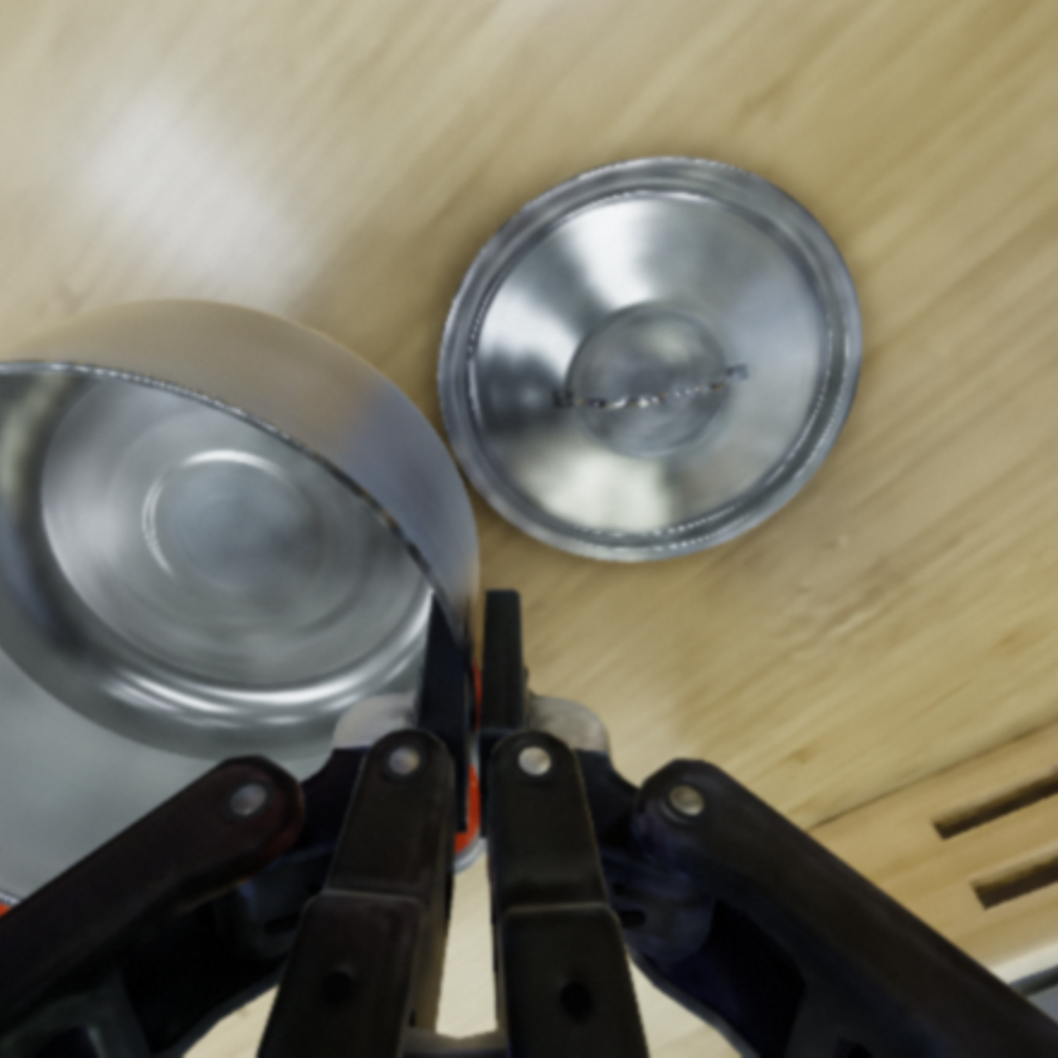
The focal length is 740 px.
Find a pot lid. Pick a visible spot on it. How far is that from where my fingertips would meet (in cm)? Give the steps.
Where the fingertips would meet: at (478, 626), depth ~ 14.1 cm
Pot lid: at (680, 411), depth ~ 21.8 cm
Ahead = object depth - fingertip depth = 21.8 - 14.1 = 7.7 cm
Right of the fingertips ~ 5.8 cm
Down from the fingertips ~ -4.5 cm
Distance = sqrt(ahead**2 + right**2 + down**2) = sqrt(7.7**2 + 5.8**2 + (-4.5)**2) = 10.6 cm
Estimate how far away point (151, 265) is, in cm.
20.7
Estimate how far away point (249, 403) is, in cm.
10.5
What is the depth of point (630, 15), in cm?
18.1
